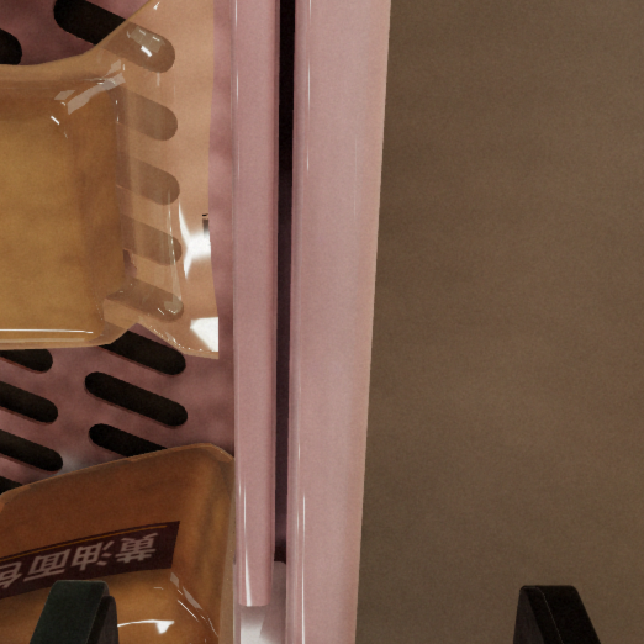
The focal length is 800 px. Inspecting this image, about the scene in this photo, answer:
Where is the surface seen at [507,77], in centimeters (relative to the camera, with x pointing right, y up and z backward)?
(5.1, 6.8, -22.1)

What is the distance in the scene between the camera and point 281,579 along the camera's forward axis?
105 mm

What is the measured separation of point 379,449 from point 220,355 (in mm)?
62

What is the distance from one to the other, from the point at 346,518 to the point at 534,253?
6.57 inches

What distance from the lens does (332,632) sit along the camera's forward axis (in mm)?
95

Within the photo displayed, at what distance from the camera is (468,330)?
0.816 ft

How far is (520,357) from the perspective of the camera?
0.252 meters

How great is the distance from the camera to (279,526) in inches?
4.17

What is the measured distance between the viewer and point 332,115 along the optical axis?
73 mm

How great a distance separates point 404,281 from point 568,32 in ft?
0.270

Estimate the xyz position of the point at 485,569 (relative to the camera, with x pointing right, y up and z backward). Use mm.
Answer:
(57, -87, -282)

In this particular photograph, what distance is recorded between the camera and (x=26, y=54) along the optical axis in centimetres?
21.4

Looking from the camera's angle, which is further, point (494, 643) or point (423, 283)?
point (494, 643)

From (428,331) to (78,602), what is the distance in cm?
16.5

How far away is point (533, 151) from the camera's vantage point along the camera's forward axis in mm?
229

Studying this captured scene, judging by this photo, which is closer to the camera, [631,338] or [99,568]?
[99,568]

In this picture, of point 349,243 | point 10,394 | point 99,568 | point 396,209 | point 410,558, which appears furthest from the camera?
point 410,558

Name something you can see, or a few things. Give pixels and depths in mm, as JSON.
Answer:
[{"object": "bread pack", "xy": [116, 226], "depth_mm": 192}]
